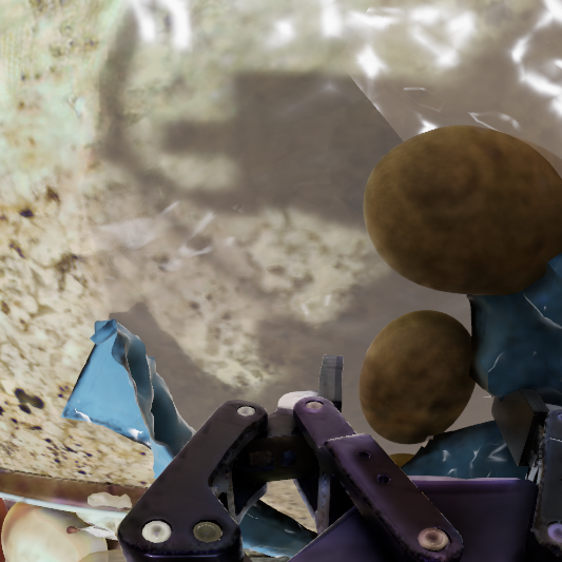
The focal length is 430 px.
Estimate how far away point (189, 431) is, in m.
0.183
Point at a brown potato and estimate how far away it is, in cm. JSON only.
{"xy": [429, 395], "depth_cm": 14.8}
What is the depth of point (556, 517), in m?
0.071
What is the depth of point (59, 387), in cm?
20.7
